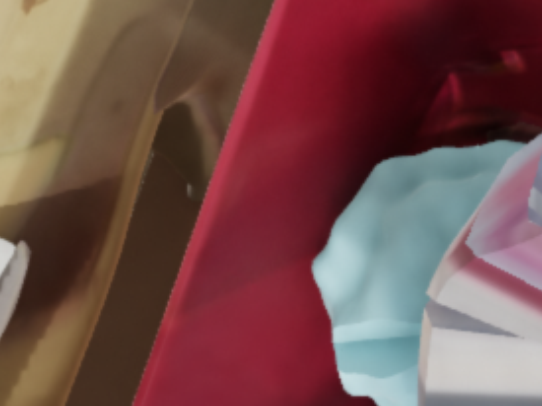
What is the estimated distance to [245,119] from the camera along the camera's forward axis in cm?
32.3

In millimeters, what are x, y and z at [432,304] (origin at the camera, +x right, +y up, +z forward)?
(51, -32, 244)

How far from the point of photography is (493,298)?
0.22 m

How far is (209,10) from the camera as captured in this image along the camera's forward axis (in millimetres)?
424

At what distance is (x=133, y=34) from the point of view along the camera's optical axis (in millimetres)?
380

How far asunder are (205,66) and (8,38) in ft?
0.33

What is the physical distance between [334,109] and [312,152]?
0.03 m

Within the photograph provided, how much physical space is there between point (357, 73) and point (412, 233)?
0.305 feet

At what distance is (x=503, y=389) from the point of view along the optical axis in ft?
0.76

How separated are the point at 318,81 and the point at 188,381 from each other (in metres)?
0.14

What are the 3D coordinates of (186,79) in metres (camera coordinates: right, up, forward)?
(-0.044, 0.065, 0.414)

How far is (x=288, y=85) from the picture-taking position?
340mm

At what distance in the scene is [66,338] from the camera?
35.6 cm

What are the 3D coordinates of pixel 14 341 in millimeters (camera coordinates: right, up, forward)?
(-104, -57, 339)

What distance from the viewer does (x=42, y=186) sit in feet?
1.14

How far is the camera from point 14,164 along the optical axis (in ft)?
1.11

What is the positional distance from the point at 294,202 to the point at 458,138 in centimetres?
14.3
